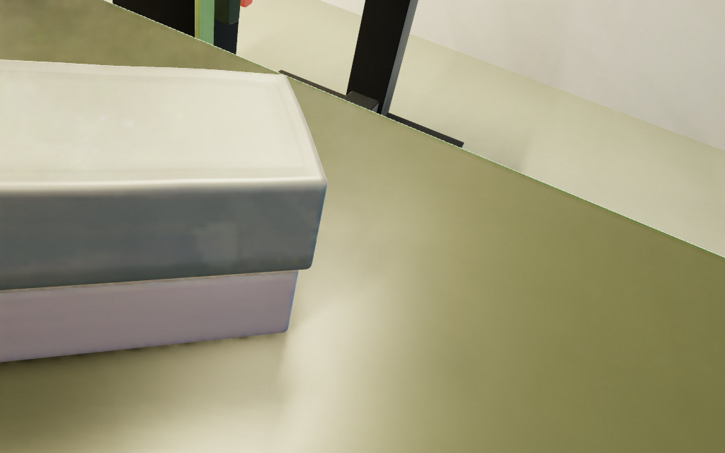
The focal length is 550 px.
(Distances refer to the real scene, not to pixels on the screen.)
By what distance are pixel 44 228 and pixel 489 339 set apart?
0.13m

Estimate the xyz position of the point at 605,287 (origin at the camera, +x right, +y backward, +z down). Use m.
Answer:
(0.090, -0.203, 0.023)

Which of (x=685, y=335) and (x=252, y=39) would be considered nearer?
(x=685, y=335)

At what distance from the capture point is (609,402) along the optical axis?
16.5 cm

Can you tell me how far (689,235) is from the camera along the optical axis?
1584 mm

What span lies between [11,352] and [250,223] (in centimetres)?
6.8

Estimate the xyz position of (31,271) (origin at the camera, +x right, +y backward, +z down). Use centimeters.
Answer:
(-7.0, -11.6, 0.9)

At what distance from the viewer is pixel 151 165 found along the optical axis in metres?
0.12

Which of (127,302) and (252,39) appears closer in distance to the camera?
(127,302)

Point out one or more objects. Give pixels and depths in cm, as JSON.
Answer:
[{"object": "gray block", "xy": [241, 192], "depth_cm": 11.6}]

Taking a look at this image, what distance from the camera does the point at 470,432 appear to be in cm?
14.8

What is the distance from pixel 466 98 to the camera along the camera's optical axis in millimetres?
1947

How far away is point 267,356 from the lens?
153 millimetres

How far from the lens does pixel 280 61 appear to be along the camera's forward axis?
6.133ft

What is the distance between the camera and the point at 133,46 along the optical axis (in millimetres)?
266

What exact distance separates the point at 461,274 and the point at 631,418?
0.221ft

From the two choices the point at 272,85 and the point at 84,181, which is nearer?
the point at 84,181

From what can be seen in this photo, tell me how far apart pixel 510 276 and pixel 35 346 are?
5.82 inches
